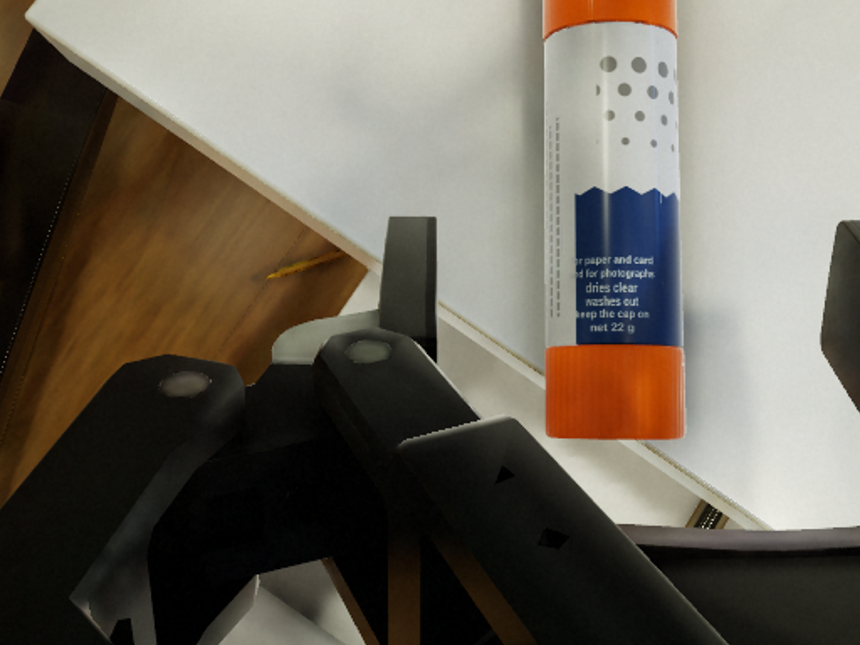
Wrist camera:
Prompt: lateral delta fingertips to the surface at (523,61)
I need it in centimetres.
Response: 1.0 cm left

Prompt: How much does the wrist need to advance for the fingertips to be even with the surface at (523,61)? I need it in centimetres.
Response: approximately 8.4 cm

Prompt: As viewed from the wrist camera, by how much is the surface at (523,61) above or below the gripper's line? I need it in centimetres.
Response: 0.9 cm up

